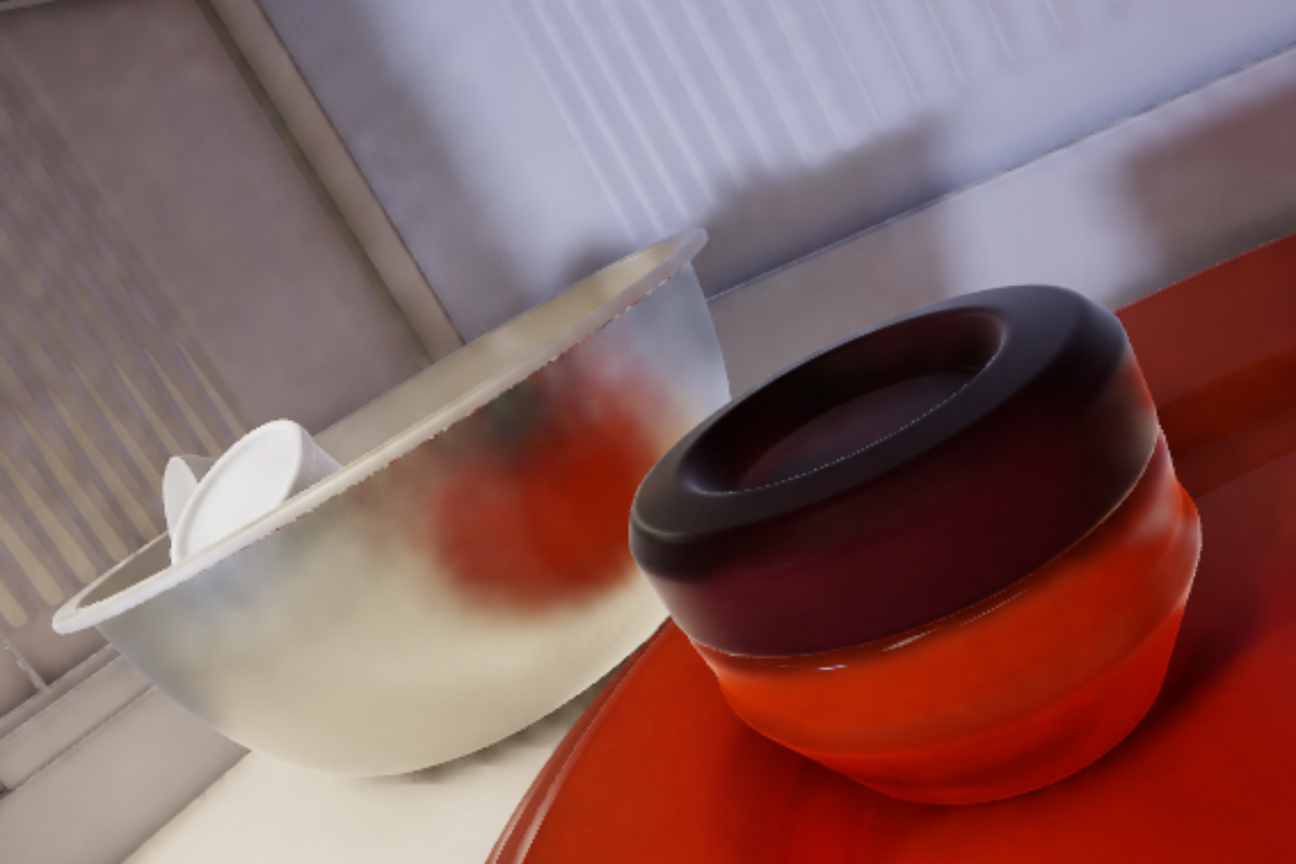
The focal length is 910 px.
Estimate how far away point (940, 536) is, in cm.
9.0
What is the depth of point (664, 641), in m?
0.163
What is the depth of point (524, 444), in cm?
16.6
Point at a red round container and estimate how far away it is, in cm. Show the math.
Location: (1118, 593)
Endpoints: (791, 747), (1197, 564)
Size in the image = √((1197 - 791)² + (747 - 564)²) = 445 px
Real size ≈ 4.9 cm
Distance = focal length × real size / size in the image = 910 × 4.9 / 445 = 10.0 cm
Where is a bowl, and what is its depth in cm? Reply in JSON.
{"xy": [542, 586], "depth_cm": 17.3}
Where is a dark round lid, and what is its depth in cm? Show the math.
Location: (757, 552)
Endpoints: (658, 596), (1135, 357)
Size in the image = √((1135 - 658)² + (596 - 357)²) = 534 px
Real size ≈ 5.8 cm
Distance = focal length × real size / size in the image = 910 × 5.8 / 534 = 9.9 cm
